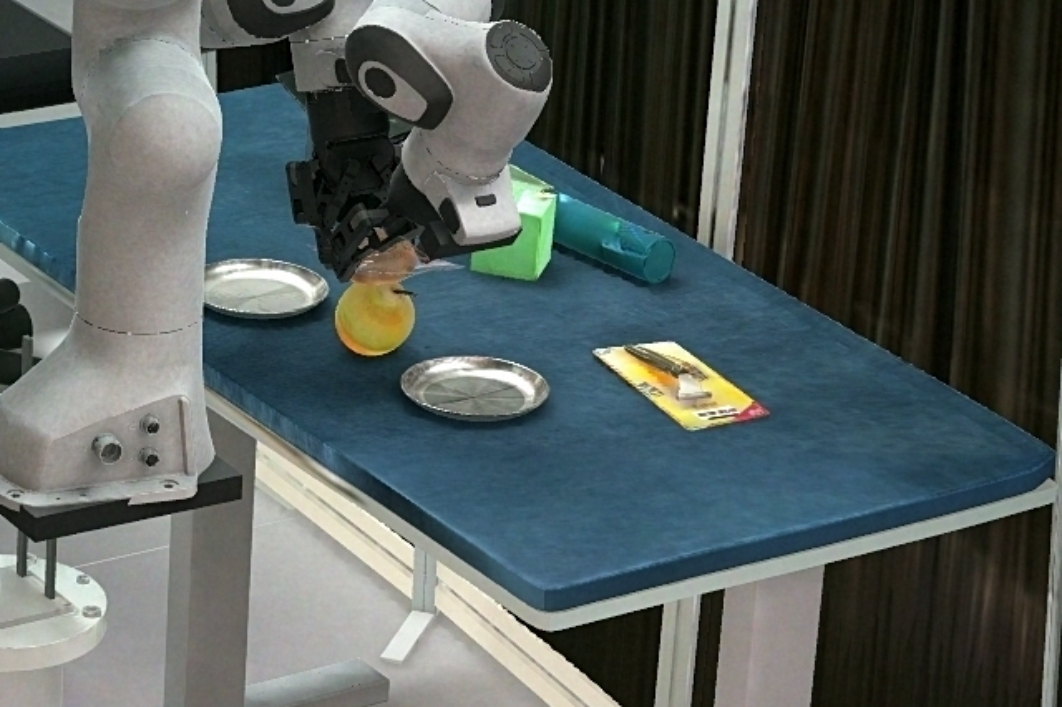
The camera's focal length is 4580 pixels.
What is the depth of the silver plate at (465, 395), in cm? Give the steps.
Real size ≈ 13.7 cm
Opposite edges: (401, 388), (549, 388)
Size in pixels = 549 - 401 = 148 px
Distance = focal length * real size / size in pixels = 4580 * 13.7 / 148 = 424.0 cm
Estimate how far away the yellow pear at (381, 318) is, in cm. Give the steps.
Real size ≈ 7.4 cm
Opposite edges: (335, 318), (414, 318)
Size in pixels = 414 - 335 = 79 px
Distance = focal length * real size / size in pixels = 4580 * 7.4 / 79 = 429.0 cm
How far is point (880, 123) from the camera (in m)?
4.60
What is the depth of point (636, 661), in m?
5.02
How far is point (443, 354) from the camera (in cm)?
432.7
